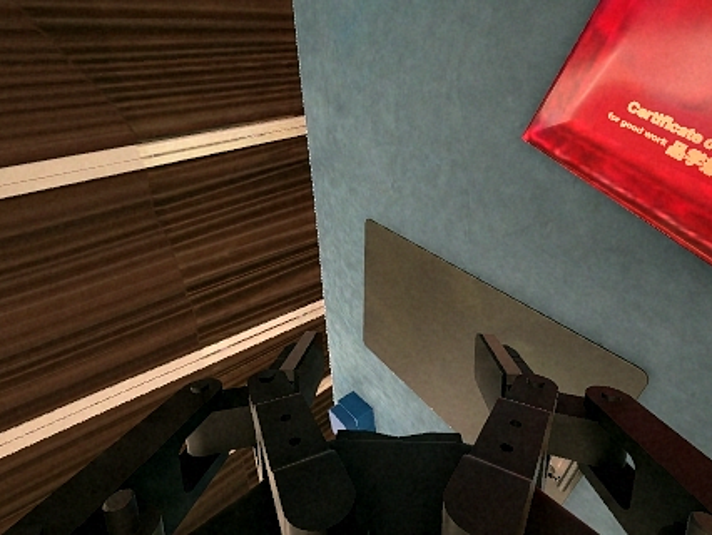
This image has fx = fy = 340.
Question: Sideways distance, fingertips to the spot at <475, 271> (centimetres)? A rough figure will do. Format: JSON Use signs: + is left.
Answer: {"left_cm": -7}

Question: Depth of the spot at <475, 271> from the viewer (centimetres)? A rough figure will do. Format: JSON
Answer: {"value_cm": 32}

Question: Tell me whether the jaws would still fall short of the spot at <580, 361> once pushed 20 cm along their axis. Format: JSON
Answer: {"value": false}

Question: In your own frame, how far and which ways do you need to move to touch the spot at <630, 208> (centimetres)? A rough figure will do. Format: JSON Count left and down and forward as positive.
Answer: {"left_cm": -14, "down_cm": -6, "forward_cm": 7}

Question: left or right to line up w/ the spot at <580, 361>? Format: JSON
Answer: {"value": "right"}

